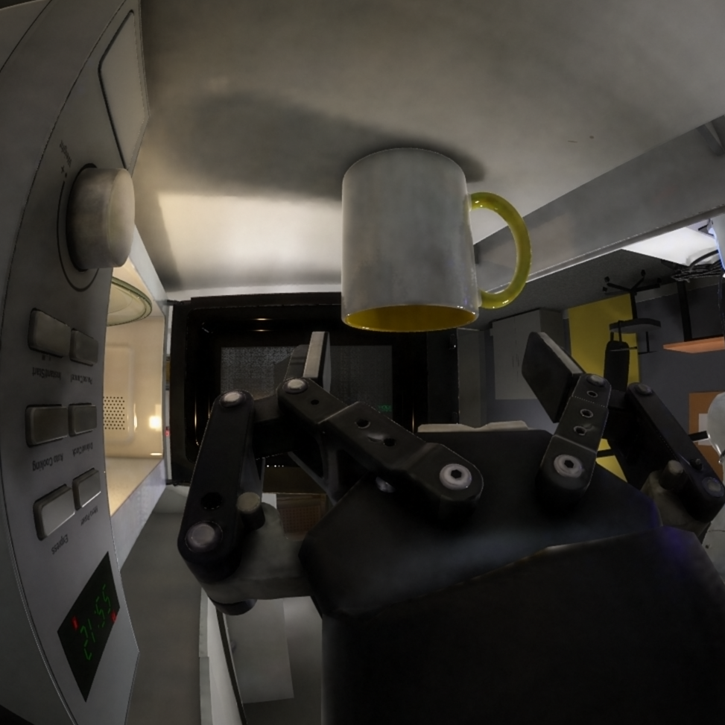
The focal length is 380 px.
Q: Report the point-to-point distance between the surface at (682, 91) and the white cup near (431, 267).
A: 17.0 centimeters
B: 8.4 centimeters
C: 12.0 centimeters
A: A
Q: How much is the distance from the surface at (91, 539) to the surface at (402, 481)?
A: 5.0 centimeters
B: 20.3 centimeters
C: 10.1 centimeters
A: C
Q: What's the camera depth reading for the surface at (682, 91)?
A: 10.3 centimeters
B: 4.9 centimeters
C: 21.5 centimeters
D: 44.8 centimeters
A: A
Q: Need depth of the surface at (260, 90) from the camera.
A: 8.0 centimeters
B: 14.2 centimeters
C: 4.5 centimeters
A: B
Q: the surface at (324, 475) further from lens than the white cup near (431, 267)
A: Yes
B: No
A: B
Q: From the camera, how far is the surface at (192, 110)?
A: 14.9 centimeters
B: 4.4 centimeters
C: 8.1 centimeters
D: 27.3 centimeters
A: A
